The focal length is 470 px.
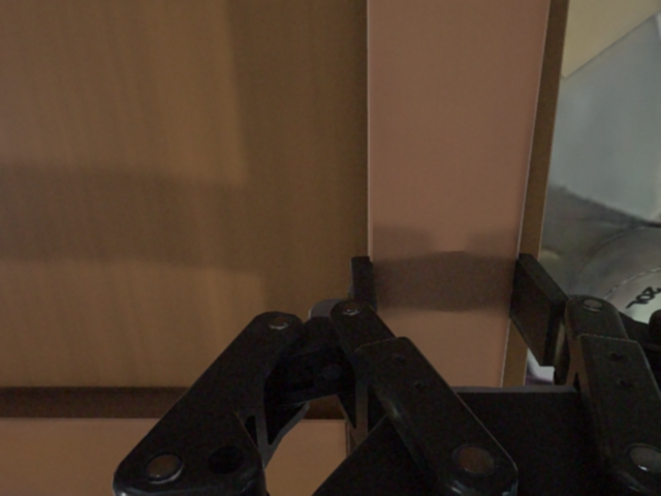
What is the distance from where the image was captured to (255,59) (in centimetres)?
16.2

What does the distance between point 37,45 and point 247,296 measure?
11.7cm

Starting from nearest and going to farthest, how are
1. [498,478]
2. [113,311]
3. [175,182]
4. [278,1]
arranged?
[498,478] → [278,1] → [175,182] → [113,311]

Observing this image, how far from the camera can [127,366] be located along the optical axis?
21.2 centimetres

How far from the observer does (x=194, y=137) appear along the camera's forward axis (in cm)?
17.3

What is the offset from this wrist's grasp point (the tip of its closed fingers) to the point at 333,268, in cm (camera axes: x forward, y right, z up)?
(2.0, -3.7, 0.2)

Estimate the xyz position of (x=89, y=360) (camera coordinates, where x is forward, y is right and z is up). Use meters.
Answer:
(0.211, -0.108, -0.050)

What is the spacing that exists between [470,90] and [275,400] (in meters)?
0.101

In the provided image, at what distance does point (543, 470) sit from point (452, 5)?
11.4cm

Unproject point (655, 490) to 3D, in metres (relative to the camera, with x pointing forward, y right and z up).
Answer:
(0.064, 0.044, -0.033)

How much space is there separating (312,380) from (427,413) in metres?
0.046

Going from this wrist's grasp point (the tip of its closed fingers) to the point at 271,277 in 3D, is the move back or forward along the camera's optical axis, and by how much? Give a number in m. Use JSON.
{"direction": "forward", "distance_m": 0.023}

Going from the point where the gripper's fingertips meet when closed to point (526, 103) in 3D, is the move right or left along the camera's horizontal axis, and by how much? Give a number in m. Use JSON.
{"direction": "right", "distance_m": 0.018}

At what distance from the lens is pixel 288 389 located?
118mm

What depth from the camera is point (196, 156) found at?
0.576 ft

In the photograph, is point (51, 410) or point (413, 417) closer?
point (413, 417)

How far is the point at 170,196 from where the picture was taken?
0.182 m

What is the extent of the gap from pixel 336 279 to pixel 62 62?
127 mm

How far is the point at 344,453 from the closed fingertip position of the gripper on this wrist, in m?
0.088

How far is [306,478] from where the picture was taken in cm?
20.6

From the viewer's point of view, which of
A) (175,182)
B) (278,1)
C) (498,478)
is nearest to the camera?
(498,478)

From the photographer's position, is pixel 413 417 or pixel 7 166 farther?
pixel 7 166

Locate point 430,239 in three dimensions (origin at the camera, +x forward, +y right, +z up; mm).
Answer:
(153, 32, 3)

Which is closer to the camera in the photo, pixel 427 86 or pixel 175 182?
pixel 427 86

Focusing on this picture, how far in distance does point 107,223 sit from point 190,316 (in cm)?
5.0

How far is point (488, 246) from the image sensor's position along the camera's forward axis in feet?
0.502

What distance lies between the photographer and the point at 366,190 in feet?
0.579
